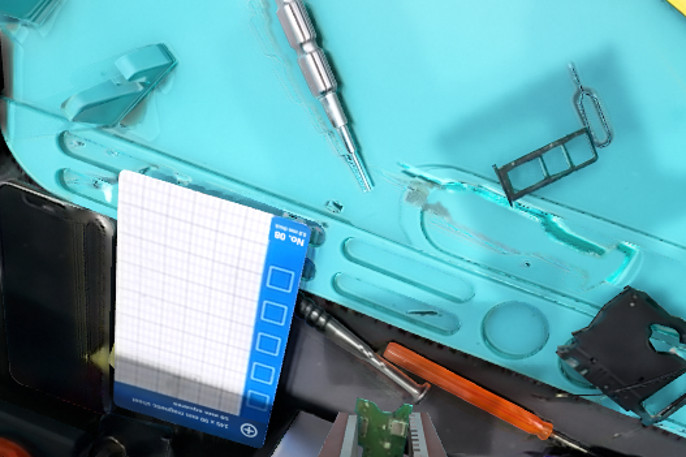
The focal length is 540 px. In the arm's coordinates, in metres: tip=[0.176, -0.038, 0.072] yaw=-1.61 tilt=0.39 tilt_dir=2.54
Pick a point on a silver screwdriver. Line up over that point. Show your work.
Silver screwdriver: at (309, 50)
Where the gripper would land: (424, 320)
Error right in the image ≈ -0.051 m
Error up in the image ≈ 0.126 m
Image right, in the arm's axes = (cos(yaw), sin(yaw)) = (cos(-1.61), sin(-1.61)) = (-0.039, -0.999)
Image up, in the arm's axes = (-sin(yaw), cos(yaw)) = (0.999, -0.039)
Move = error right × image right + error up × image up = -0.051 × (-0.039, -0.999) + 0.126 × (0.999, -0.039) = (0.128, 0.046) m
New position = tip + move = (0.176, -0.038) + (0.128, 0.046) = (0.304, 0.008) m
Distance to move = √(0.128² + 0.046²) = 0.136 m
Lined up before the move (within 0.02 m)? 0.136 ≥ 0.02, so no
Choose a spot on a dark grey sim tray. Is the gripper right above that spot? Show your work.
Dark grey sim tray: at (560, 143)
Where the gripper would land: (424, 320)
Error right in the image ≈ 0.055 m
Error up in the image ≈ 0.090 m
Image right, in the arm's axes = (cos(yaw), sin(yaw)) = (cos(-1.61), sin(-1.61)) = (-0.039, -0.999)
Image up, in the arm's axes = (-sin(yaw), cos(yaw)) = (0.999, -0.039)
Move = error right × image right + error up × image up = 0.055 × (-0.039, -0.999) + 0.090 × (0.999, -0.039) = (0.088, -0.058) m
New position = tip + move = (0.176, -0.038) + (0.088, -0.058) = (0.264, -0.096) m
Distance to move = √(0.088² + (-0.058)²) = 0.105 m
Lined up (within 0.02 m)? 0.105 ≥ 0.02, so no
